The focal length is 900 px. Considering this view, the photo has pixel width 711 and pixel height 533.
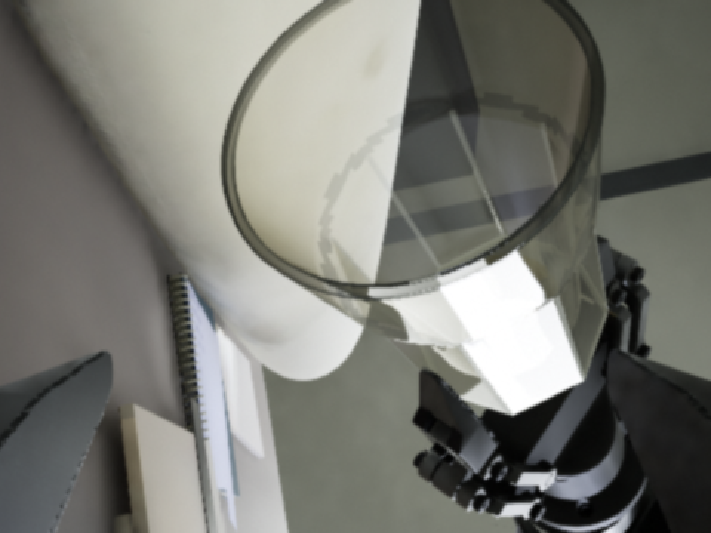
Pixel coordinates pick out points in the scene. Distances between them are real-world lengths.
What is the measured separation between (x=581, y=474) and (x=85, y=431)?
280 millimetres

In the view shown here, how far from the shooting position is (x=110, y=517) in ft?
1.906

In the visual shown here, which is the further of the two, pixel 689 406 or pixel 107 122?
pixel 107 122

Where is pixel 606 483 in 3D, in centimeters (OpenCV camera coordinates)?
(11.2, 9.7, 40.5)

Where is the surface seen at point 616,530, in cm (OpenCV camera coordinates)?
(12.6, 12.8, 43.7)

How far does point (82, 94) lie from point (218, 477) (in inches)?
15.81

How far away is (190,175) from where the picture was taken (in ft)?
2.290

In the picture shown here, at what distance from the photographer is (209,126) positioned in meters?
0.630

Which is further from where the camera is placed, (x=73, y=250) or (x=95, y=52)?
(x=73, y=250)

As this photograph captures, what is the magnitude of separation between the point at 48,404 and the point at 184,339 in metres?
0.751

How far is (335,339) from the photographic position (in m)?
1.079

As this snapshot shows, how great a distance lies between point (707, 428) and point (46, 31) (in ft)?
1.802

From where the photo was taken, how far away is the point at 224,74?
0.575 m

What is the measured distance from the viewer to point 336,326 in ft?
3.441

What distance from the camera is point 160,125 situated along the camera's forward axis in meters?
0.633

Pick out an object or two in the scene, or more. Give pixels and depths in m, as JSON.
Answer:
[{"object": "book", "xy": [188, 373], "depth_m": 0.852}, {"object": "cream rectangular slab", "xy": [153, 447], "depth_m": 0.635}, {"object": "drinking glass", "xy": [446, 203], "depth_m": 0.281}]

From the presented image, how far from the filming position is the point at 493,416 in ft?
1.143

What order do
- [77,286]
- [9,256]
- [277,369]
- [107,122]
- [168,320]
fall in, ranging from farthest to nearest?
[277,369] → [168,320] → [107,122] → [77,286] → [9,256]
